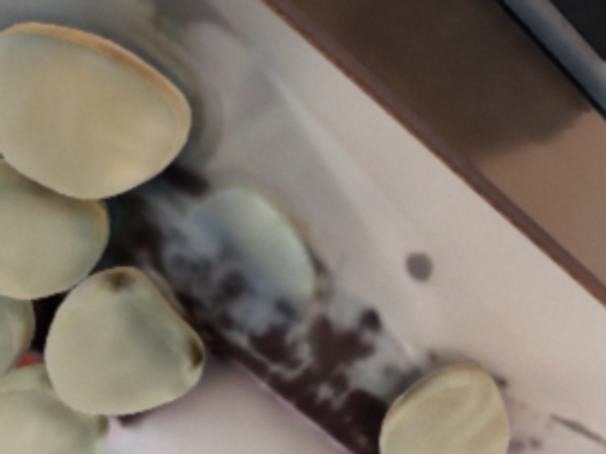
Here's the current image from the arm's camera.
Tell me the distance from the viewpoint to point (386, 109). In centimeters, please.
approx. 20.4 cm
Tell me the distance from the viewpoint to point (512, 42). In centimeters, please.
approx. 105.0 cm
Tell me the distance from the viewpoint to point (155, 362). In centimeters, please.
approx. 22.3 cm
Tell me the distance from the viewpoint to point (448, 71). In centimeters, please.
approx. 108.3 cm
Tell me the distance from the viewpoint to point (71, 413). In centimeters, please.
approx. 24.2 cm
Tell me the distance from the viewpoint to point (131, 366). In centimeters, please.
approx. 22.4 cm
